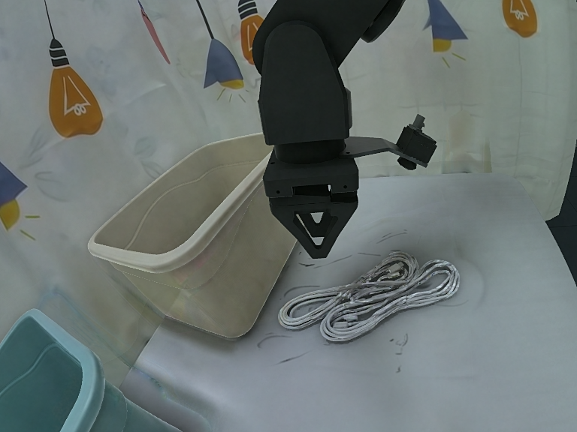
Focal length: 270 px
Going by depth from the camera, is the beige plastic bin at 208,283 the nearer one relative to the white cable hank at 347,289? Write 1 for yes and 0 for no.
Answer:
1
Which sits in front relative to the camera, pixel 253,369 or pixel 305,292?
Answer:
Pixel 253,369.
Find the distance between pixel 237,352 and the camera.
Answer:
Approx. 11.6 in.
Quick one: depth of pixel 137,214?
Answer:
Approx. 14.5 in.
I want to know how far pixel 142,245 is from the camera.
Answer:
Approx. 14.5 in.
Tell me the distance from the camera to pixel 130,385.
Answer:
Approx. 10.8 in.
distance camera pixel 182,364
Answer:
Approx. 11.6 in.
